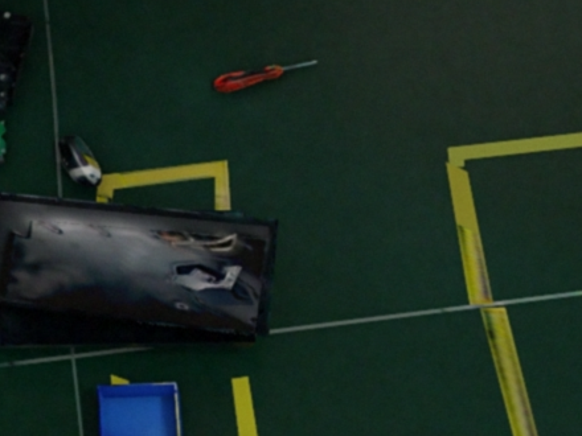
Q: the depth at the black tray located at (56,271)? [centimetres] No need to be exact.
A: 435
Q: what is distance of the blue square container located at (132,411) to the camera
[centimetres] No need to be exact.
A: 435
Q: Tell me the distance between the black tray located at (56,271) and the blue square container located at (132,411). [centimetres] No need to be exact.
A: 21
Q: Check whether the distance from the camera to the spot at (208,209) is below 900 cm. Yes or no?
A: yes
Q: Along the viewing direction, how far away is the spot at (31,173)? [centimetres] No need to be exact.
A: 448
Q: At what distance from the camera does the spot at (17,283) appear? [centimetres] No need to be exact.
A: 434
